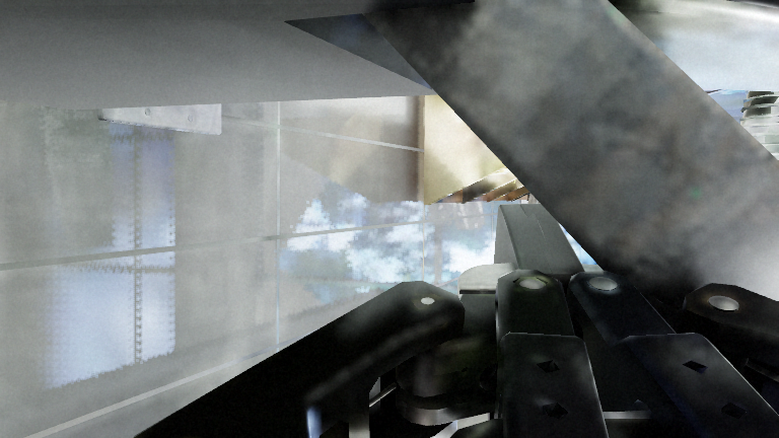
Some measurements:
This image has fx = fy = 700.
Query: Determine the displacement, expressed in the gripper frame, that brings the fingertips to the spot at [19, 80]. Use centimetres. Roughly is fine. Reply in plain English.
Result: Roughly 16 cm to the left, 2 cm up and 9 cm forward.
Query: After a 20 cm push forward along its pointing axis, is the end effector still shy of the spot at [103, 149]? (Y/N)
Result: Y
Query: I need to know whether the spot at [198, 119] is less than 100 cm from the hand's fingertips. (Y/N)
Result: Y
Query: Is the spot at [103, 149] left or right of the robot hand? Tell me briefly.
Result: Confirmed: left.
